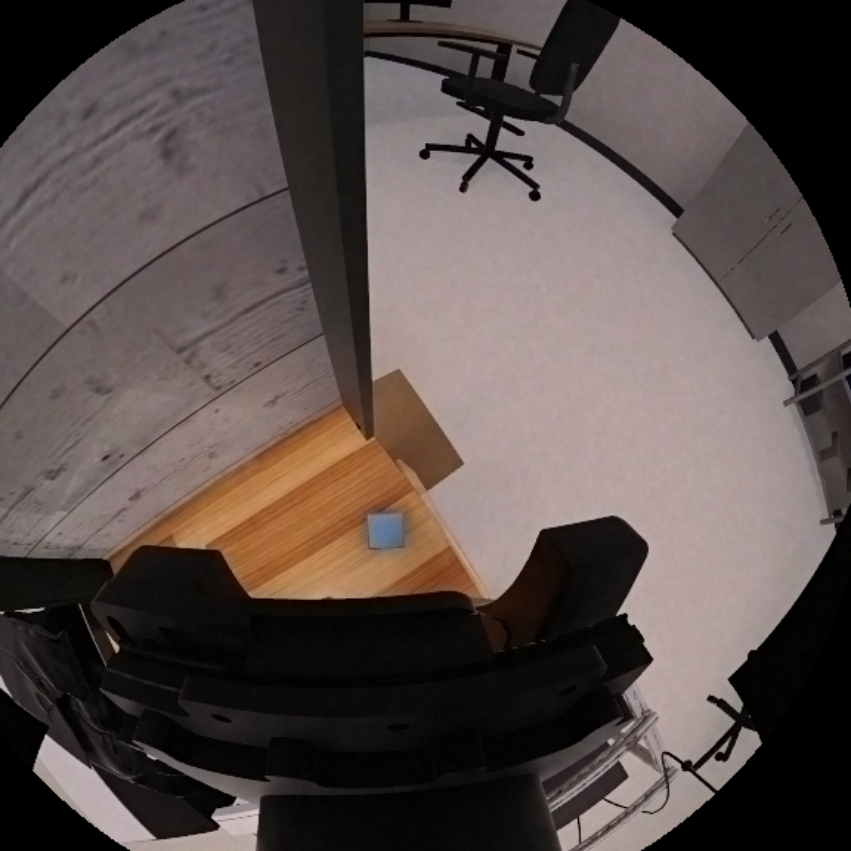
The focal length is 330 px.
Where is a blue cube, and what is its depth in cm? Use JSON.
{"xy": [378, 531], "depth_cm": 25.9}
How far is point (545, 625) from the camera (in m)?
0.049
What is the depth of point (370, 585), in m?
0.274
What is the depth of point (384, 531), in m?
0.259
